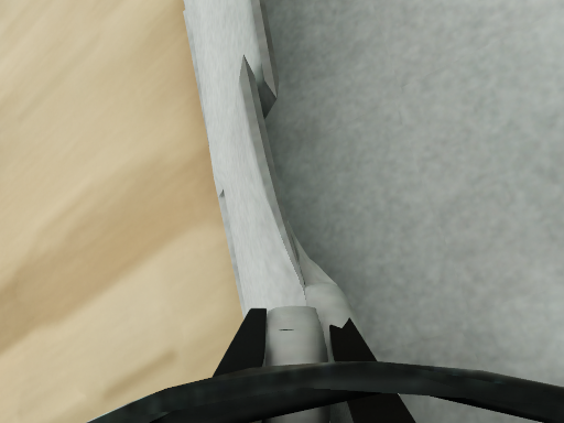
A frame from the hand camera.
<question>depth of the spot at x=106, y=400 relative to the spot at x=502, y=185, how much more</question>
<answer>It's 9.2 centimetres farther away.</answer>
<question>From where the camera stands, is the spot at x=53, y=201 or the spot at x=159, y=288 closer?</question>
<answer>Looks like the spot at x=159, y=288.</answer>
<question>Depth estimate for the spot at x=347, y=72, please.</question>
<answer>I'd say 19.9 centimetres.</answer>
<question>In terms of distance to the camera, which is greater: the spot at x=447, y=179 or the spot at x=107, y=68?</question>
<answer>The spot at x=107, y=68 is the more distant one.</answer>
